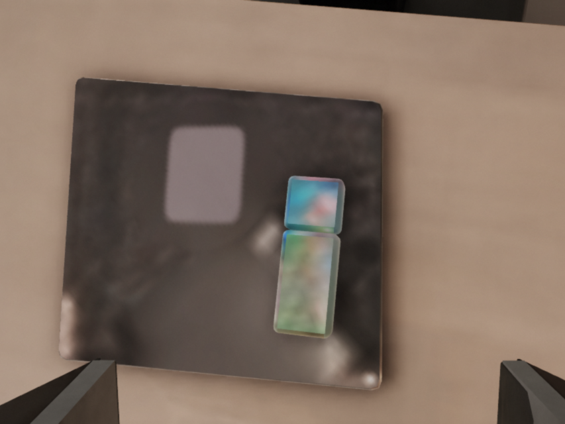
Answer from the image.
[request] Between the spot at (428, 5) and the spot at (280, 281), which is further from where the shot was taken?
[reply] The spot at (428, 5).
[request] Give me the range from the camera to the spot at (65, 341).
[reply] ~11.1 inches.
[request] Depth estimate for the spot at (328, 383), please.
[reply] ~9.9 inches.
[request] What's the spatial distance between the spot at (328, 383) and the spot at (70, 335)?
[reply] ~6.0 inches.
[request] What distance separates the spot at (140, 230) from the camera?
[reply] ~11.2 inches.
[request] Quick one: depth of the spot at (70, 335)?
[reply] ~11.1 inches.
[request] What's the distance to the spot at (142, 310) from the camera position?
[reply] ~10.9 inches.
